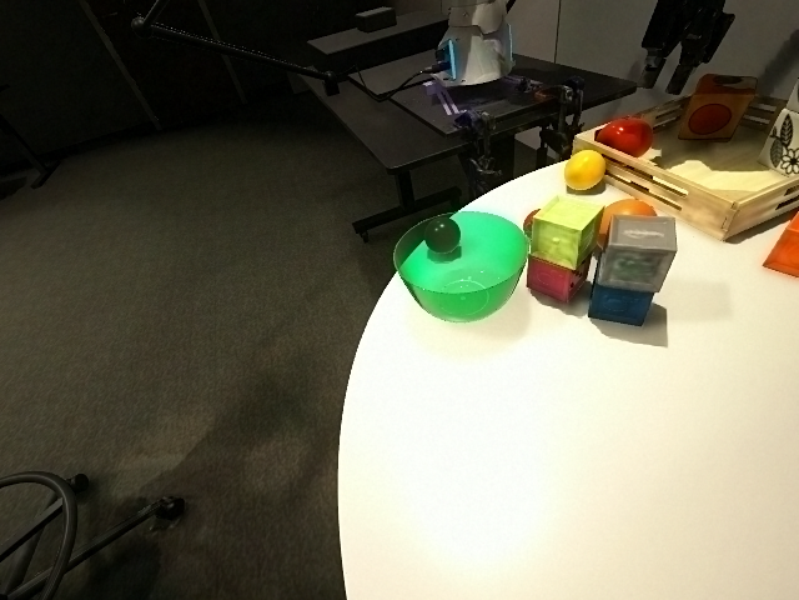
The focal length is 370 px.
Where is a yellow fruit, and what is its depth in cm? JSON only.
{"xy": [593, 165], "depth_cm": 56.8}
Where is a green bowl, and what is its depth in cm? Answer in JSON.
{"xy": [435, 271], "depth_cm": 50.3}
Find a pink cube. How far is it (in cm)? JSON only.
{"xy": [569, 281], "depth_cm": 42.1}
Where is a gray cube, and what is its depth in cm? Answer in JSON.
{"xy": [636, 248], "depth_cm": 34.1}
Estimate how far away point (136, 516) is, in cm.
100.3
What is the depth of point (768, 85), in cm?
113.3
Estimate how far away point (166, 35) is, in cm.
69.3
